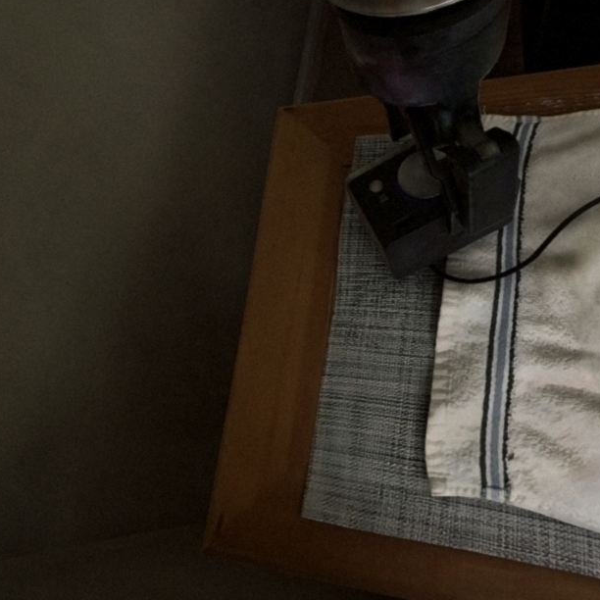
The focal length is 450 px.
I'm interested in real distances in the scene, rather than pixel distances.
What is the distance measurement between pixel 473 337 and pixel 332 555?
181mm

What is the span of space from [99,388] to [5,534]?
18.7 centimetres

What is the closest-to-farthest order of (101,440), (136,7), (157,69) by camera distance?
(101,440)
(136,7)
(157,69)

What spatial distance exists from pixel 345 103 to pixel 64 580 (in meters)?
0.548

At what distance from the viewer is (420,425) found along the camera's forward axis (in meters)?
0.321

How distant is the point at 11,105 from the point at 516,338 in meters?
0.535

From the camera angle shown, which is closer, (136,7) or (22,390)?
(22,390)

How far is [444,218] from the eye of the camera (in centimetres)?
29.8

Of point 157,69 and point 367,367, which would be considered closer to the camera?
point 367,367

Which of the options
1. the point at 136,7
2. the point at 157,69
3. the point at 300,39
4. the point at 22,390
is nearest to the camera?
the point at 22,390

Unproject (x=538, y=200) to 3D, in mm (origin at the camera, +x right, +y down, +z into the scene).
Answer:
(184, -76, 347)

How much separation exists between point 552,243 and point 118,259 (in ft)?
1.747

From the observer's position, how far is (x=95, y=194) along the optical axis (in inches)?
23.17

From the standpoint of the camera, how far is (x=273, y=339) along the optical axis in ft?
1.239

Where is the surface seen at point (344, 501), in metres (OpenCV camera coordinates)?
(0.031, 0.141, 0.314)

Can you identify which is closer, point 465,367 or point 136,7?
point 465,367

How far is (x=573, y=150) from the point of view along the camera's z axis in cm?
34.7

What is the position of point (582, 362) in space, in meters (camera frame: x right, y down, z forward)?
(0.187, 0.041, 0.298)

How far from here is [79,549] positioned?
561 mm

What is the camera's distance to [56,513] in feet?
1.786

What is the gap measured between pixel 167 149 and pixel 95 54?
6.74 inches

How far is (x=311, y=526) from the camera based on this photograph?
0.318 metres

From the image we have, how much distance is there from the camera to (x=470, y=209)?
234mm
